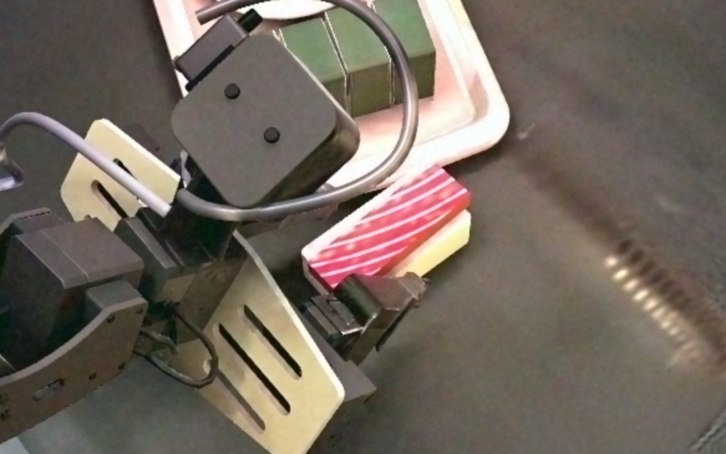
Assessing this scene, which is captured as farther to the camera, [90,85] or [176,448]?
[90,85]

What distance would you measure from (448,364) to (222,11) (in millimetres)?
211

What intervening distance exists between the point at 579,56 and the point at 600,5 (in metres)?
0.034

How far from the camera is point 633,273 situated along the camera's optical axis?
633 millimetres

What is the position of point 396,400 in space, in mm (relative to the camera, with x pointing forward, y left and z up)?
(604, -14, -75)

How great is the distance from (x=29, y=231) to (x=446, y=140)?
248 mm

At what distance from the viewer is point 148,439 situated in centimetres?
59.7

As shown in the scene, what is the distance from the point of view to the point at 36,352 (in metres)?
0.452

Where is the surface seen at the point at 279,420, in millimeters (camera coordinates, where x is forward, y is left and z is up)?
(502, 30, -70)

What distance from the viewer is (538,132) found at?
0.670m

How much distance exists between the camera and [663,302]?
62.6 cm

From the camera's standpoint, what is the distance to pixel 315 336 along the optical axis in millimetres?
511

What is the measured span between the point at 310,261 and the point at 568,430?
13.1 centimetres

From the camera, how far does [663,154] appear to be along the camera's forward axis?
66.3 centimetres

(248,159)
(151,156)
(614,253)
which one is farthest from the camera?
(614,253)

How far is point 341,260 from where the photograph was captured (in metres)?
0.600

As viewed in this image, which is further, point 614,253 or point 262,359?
point 614,253

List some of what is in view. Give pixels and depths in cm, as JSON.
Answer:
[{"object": "toy tuna slice", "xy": [372, 240], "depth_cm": 60.4}]
